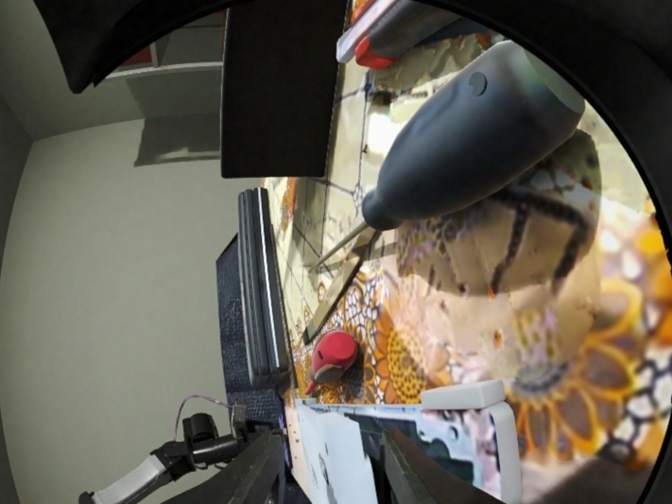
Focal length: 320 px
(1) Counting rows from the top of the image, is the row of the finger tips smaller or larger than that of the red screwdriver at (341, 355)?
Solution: larger
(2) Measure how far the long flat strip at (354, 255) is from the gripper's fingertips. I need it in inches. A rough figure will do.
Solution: approximately 5 in
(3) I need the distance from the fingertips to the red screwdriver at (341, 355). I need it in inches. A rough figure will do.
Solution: approximately 4 in
